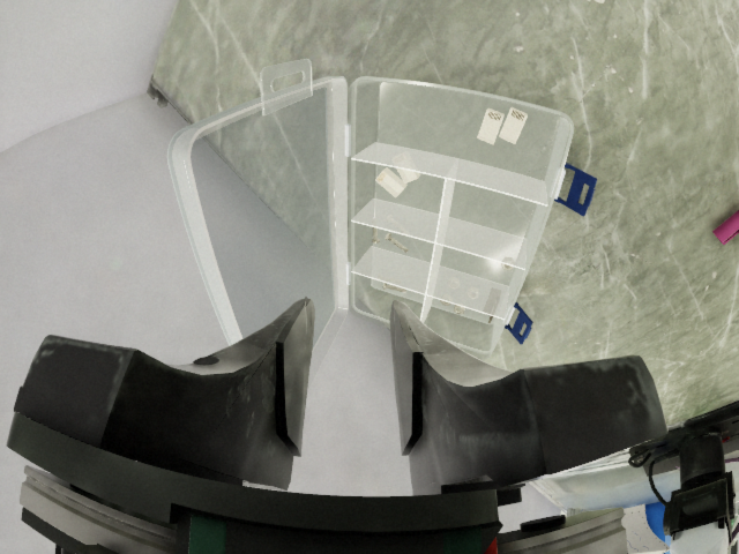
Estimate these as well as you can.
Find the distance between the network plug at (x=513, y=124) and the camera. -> 7.1 inches.
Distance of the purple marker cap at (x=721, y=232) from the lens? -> 5.6 inches.
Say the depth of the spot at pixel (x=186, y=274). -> 10.9 inches.
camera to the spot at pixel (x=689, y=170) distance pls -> 5.7 inches.
